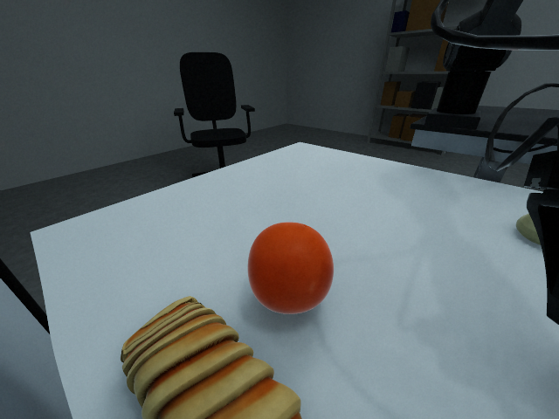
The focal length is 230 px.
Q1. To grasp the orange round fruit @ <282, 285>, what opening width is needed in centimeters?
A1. Something like 6.8 cm.

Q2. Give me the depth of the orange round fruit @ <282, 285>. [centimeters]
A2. 16.9 cm or so.

